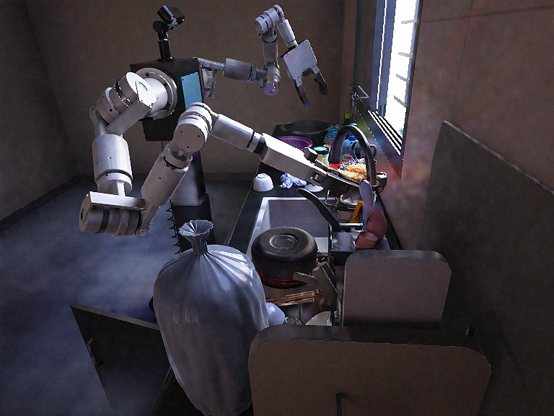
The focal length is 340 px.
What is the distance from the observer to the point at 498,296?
0.47 m

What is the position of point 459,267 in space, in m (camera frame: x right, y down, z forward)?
(0.314, 0.102, 0.591)

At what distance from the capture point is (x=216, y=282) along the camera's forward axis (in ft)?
1.96

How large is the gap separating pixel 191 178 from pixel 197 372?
101.3cm

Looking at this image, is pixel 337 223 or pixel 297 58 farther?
pixel 297 58

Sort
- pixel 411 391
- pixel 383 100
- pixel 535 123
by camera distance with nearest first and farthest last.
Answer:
pixel 535 123 → pixel 411 391 → pixel 383 100

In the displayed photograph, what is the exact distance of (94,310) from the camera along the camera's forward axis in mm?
1016

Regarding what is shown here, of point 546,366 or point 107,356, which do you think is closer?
point 546,366

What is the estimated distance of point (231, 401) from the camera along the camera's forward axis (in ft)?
2.10

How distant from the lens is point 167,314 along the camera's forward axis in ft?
1.92

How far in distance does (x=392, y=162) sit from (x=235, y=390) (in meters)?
0.84

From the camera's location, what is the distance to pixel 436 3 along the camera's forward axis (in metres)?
0.74

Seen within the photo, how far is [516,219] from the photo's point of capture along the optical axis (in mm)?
434

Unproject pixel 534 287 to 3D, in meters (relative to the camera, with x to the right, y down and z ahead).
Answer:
(0.296, 0.091, 0.396)

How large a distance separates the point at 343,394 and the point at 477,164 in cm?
39.5

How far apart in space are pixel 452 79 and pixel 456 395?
54.4 centimetres

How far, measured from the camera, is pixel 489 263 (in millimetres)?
496
